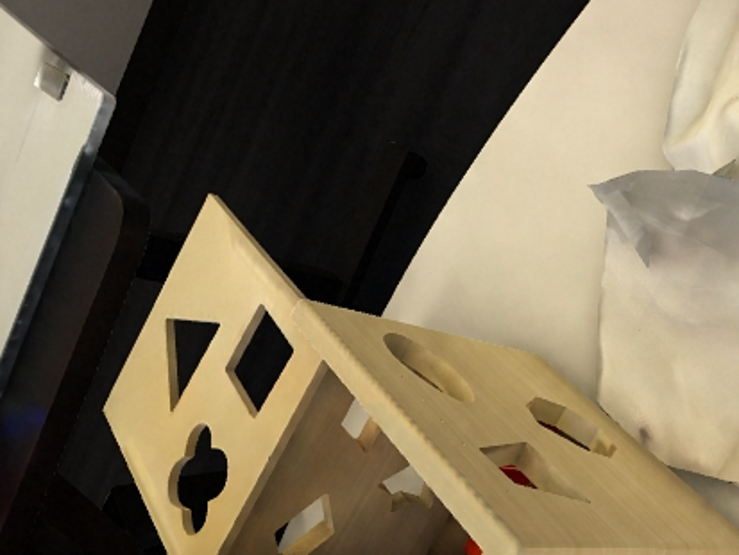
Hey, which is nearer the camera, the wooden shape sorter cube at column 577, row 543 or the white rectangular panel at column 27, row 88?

wooden shape sorter cube

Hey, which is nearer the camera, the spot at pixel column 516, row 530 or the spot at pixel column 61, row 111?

spot at pixel column 516, row 530

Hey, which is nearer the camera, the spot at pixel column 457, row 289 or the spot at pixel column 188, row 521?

spot at pixel column 188, row 521

